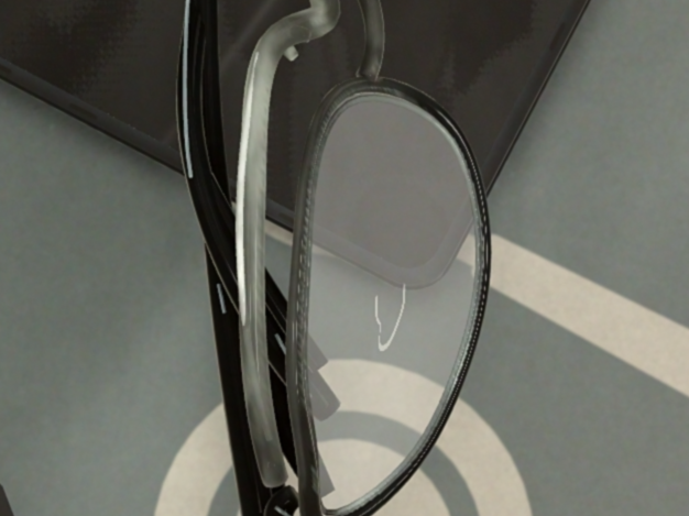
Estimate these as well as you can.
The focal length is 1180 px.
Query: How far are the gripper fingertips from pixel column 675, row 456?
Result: Roughly 121 millimeters.
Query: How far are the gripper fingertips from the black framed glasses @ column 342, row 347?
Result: Roughly 40 millimeters.
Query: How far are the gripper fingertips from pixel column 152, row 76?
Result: Roughly 126 millimeters.
